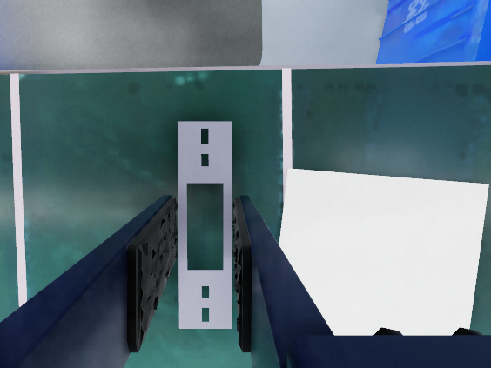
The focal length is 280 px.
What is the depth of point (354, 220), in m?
0.130
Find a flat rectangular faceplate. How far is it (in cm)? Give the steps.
Location: (193, 291)
Edge pixels: (204, 122), (204, 328)
Size in pixels = 328 - 122 = 206 px
True size ≈ 8.4 cm
Depth = focal length × true size / size in pixels = 280 × 8.4 / 206 = 11.4 cm
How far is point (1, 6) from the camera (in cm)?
50.1
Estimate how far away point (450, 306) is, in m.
0.131
